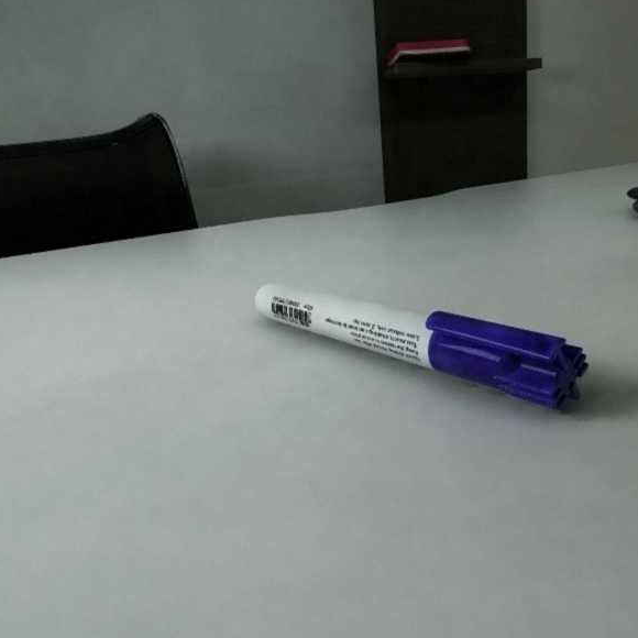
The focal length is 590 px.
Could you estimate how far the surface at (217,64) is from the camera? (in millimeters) Around 854 millimetres
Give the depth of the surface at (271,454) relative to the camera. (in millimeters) Around 137 millimetres
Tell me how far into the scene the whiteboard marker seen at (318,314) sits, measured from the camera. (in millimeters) Around 206 millimetres
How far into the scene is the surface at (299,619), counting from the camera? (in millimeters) Around 90 millimetres
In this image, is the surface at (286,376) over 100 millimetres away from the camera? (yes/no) Yes
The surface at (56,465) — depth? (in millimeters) Around 140 millimetres
